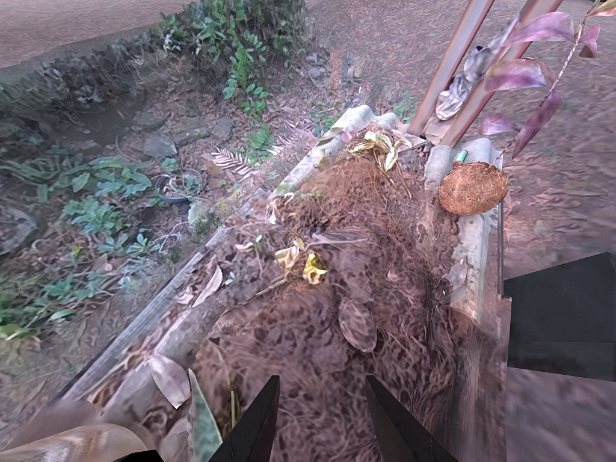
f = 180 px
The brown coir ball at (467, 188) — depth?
0.267 m.
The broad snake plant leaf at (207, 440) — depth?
0.158 m.
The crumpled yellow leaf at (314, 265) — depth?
0.226 m.
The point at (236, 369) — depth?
0.194 m.
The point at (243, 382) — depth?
0.183 m.
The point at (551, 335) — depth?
0.315 m.
